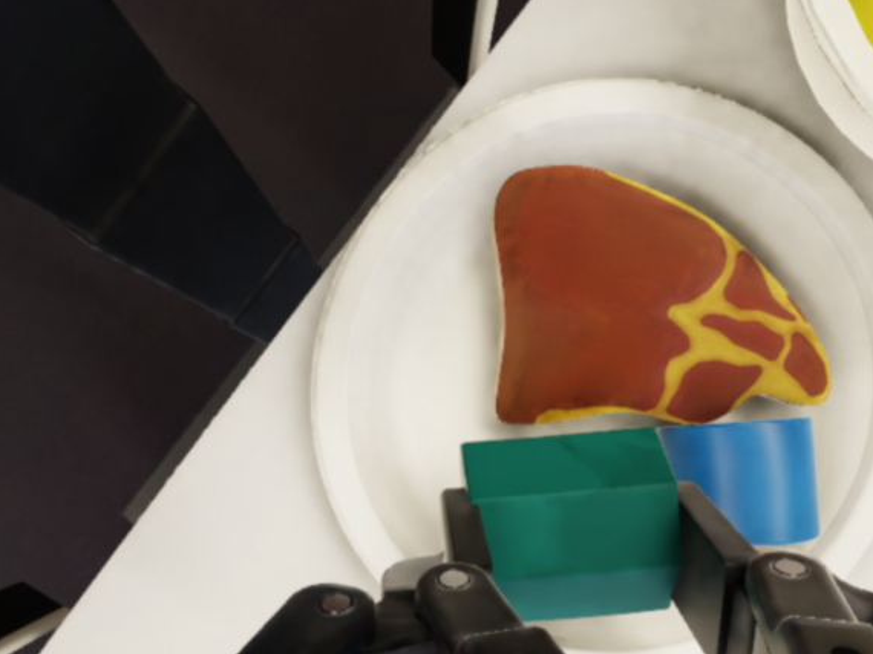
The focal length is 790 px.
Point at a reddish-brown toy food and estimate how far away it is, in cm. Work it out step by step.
Pixel: (608, 317)
Opposite edges: (497, 295), (788, 295)
Size in pixels = 788 - 497 = 291 px
Real size ≈ 7.0 cm
Depth = focal length · real size / size in pixels = 790 · 7.0 / 291 = 19.0 cm
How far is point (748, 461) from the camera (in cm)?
18.5
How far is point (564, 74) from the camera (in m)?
0.210
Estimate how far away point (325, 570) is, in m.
0.213
